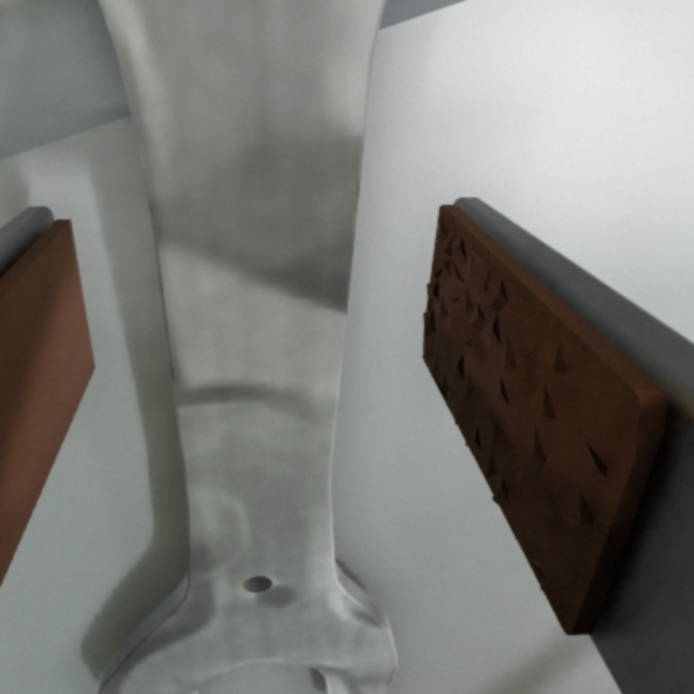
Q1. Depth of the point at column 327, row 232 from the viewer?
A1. The depth is 3.4in.

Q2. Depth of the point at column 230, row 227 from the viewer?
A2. The depth is 3.3in.

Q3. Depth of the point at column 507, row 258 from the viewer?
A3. The depth is 2.6in.

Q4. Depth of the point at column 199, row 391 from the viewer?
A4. The depth is 4.0in.

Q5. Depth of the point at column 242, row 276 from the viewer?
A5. The depth is 3.5in.

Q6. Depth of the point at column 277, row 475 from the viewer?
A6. The depth is 4.7in.

